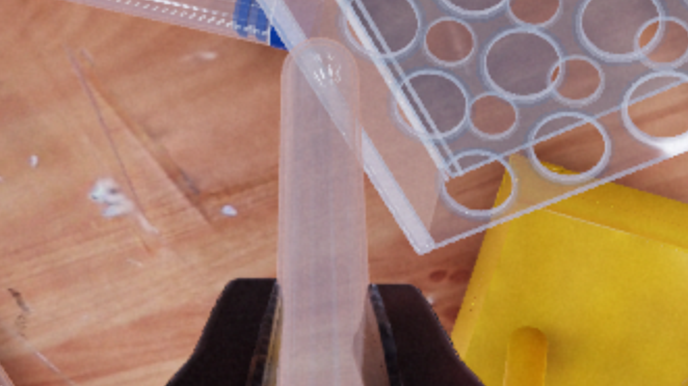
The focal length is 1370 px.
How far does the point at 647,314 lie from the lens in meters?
0.297

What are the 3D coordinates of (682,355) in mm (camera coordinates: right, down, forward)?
(74, 36, 301)

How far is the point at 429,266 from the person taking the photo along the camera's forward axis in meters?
0.317

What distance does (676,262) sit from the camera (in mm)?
289

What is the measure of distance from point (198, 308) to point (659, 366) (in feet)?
0.363

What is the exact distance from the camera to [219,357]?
0.144 meters

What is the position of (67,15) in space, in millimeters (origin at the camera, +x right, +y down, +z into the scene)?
(-61, -39, 300)

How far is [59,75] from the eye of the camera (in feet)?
1.012

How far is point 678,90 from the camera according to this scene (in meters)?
0.284

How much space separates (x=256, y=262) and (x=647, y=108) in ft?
0.323

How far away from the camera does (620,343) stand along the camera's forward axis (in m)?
0.302

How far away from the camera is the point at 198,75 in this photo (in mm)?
302

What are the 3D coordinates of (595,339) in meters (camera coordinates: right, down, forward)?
(0.055, 0.032, 0.303)

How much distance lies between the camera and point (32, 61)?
0.308 meters

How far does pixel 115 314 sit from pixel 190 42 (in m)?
0.080

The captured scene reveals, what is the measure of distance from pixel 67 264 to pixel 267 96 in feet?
0.240
